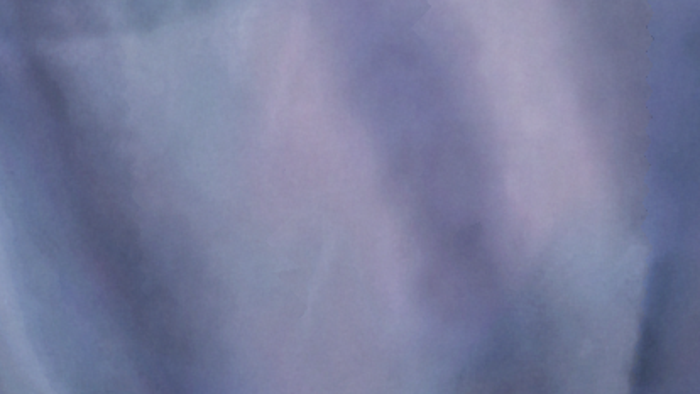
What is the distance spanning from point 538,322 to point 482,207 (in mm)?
23

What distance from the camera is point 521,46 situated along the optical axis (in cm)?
22.0

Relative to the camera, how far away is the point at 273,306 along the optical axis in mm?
229

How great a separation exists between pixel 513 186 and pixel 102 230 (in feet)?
0.23

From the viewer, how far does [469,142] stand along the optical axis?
8.94 inches

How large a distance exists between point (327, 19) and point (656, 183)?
0.06 metres

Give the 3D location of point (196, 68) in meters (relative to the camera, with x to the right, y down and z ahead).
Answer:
(-0.025, -0.021, 0.217)

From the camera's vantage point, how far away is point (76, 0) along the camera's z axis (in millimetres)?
210

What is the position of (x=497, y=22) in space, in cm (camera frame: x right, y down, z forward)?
(2.3, -2.8, 22.0)

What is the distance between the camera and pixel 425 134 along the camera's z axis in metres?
0.23

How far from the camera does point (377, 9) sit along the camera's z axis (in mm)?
224

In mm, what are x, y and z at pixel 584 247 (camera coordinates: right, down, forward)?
(39, 9, 229)

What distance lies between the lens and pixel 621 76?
222 mm

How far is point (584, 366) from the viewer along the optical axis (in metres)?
0.24

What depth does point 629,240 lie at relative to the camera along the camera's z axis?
0.754 feet
